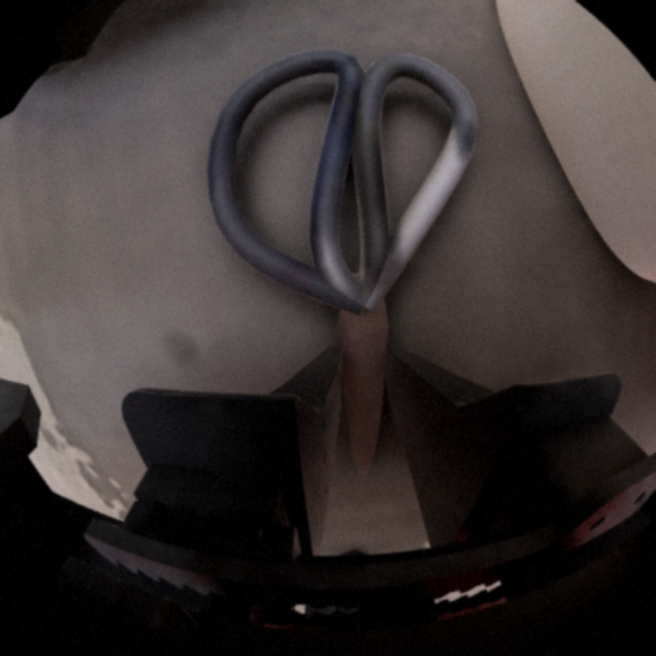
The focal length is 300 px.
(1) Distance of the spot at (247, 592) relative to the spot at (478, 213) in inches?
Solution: 5 inches
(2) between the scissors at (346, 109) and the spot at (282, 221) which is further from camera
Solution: The spot at (282, 221)
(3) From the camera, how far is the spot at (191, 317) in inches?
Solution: 5 inches
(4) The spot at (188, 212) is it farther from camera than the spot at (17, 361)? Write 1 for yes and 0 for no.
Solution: 0
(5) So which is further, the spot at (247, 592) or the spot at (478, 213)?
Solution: The spot at (478, 213)
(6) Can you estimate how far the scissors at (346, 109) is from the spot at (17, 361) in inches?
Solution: 10 inches
